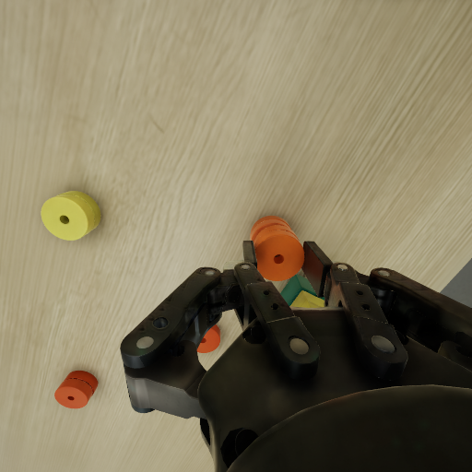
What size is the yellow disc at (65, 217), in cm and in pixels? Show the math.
True size ≈ 3.7 cm
Edges: (46, 227), (89, 206)
Size in the image = √((89 - 46)² + (227 - 206)²) = 48 px
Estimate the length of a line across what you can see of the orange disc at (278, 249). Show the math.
True size ≈ 3.7 cm
Edges: (276, 230), (283, 280)
Size in the image = √((283 - 276)² + (280 - 230)²) = 50 px
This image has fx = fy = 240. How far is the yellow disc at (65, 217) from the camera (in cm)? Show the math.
Depth = focal length · true size / size in the image = 240 · 3.7 / 48 = 18.5 cm
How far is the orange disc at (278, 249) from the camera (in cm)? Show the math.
Depth = focal length · true size / size in the image = 240 · 3.7 / 50 = 17.8 cm
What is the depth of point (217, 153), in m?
0.19
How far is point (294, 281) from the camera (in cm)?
21.9
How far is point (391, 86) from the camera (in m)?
0.17
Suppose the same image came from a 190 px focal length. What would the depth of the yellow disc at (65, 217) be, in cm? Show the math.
Depth = focal length · true size / size in the image = 190 · 3.7 / 48 = 14.6 cm
